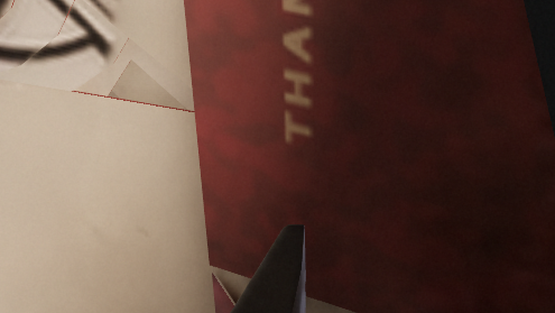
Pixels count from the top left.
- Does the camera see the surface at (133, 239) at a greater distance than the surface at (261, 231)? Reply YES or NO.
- YES
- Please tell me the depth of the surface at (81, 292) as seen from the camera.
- The distance between the lens and the surface at (81, 292) is 20.0 cm.
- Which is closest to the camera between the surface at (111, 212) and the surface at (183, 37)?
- Of the two, the surface at (111, 212) and the surface at (183, 37), the one nearest the camera is the surface at (183, 37).
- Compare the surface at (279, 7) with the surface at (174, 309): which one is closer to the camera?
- Comparing how far the surface at (279, 7) and the surface at (174, 309) are from the camera, the nearer is the surface at (279, 7).
